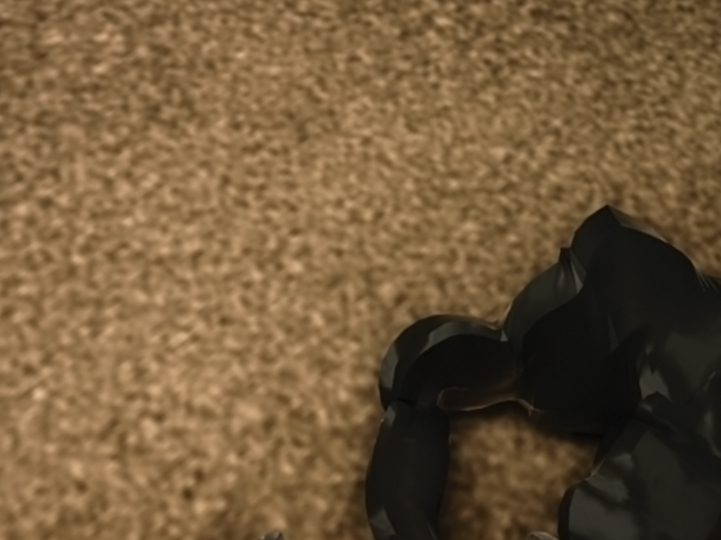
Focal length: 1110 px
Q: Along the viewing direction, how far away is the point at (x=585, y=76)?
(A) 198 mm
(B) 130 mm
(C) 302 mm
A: (A) 198 mm
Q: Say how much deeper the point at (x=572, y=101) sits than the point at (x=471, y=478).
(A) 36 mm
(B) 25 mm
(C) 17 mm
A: (A) 36 mm
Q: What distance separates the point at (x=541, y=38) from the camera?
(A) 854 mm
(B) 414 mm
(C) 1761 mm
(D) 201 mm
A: (D) 201 mm
